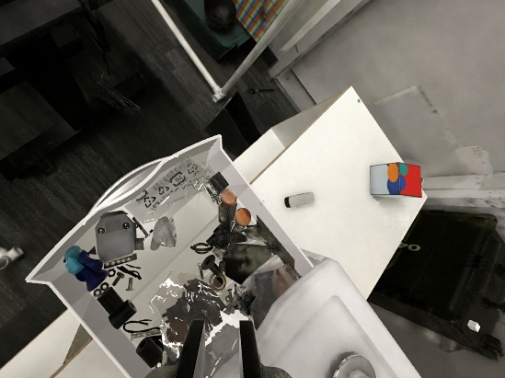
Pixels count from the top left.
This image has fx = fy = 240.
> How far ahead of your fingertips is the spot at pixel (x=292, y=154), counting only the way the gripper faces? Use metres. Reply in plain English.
0.285m or so.
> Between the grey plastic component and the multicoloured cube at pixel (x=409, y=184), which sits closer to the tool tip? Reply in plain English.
That would be the grey plastic component.
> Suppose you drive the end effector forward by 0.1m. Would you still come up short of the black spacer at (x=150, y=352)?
no
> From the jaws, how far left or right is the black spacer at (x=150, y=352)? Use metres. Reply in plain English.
0.057m left.
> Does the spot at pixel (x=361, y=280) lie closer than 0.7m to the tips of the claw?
yes
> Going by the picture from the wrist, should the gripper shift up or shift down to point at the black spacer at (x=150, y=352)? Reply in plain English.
I'd say down.
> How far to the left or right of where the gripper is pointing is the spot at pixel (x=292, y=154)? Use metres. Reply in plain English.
It's 0.107m right.
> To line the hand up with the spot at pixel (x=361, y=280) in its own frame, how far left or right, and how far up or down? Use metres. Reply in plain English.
Shift 0.235m right and 0.109m down.
